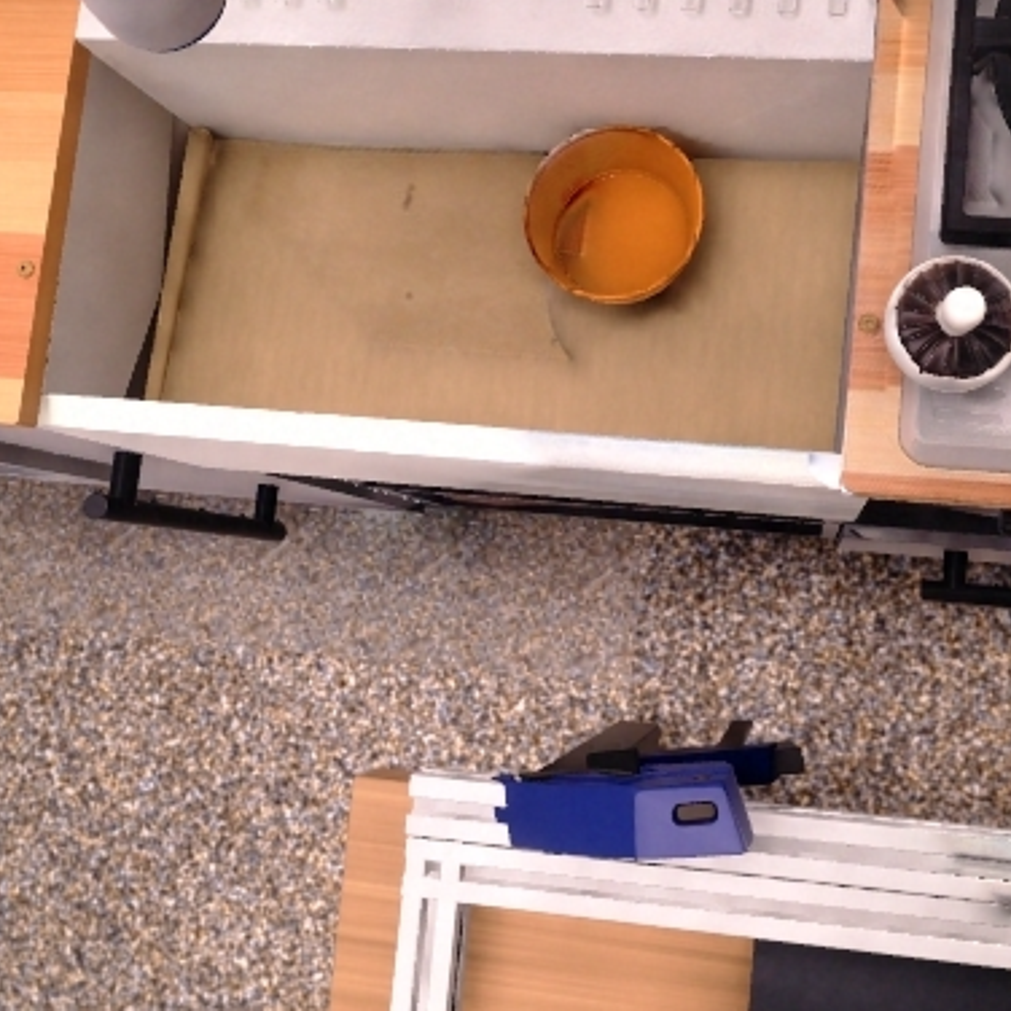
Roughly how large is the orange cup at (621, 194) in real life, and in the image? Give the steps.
Physical span ≈ 7.7 cm
Endpoints: (573, 292), (653, 132)
Apparent span = √((653 − 573)² + (292 − 132)²) = 179 px
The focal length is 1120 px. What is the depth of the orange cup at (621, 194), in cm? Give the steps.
Depth = focal length × physical span / apparent span = 1120 × 7.7 / 179 = 48.2 cm
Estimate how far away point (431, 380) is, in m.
0.52
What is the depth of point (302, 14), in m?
0.45
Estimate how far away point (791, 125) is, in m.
0.48
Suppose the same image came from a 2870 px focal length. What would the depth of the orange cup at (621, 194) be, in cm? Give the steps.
Depth = focal length × physical span / apparent span = 2870 × 7.7 / 179 = 123.5 cm
